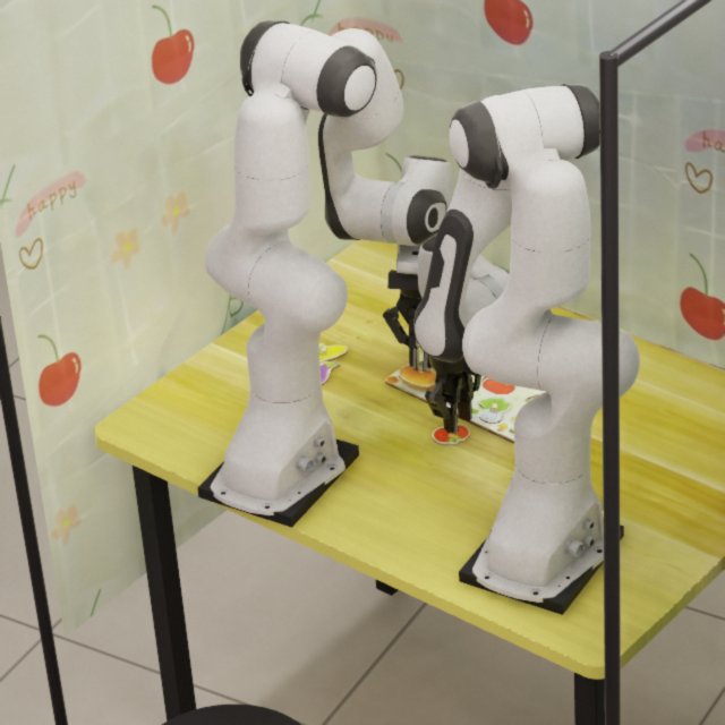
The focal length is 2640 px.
viewer distance to the surface at (384,644):
4.91 m
measured distance the surface at (384,644) to the surface at (347,582):
0.20 m
farther object (the surface at (649,438) | the surface at (347,582)):
the surface at (347,582)
the surface at (685,586) depth:
3.85 m
the surface at (421,588) z distance from camera:
3.88 m
3D distance between the surface at (378,402) and the surface at (421,588):
0.48 m
the surface at (649,438)–the surface at (685,586) distance:
0.36 m
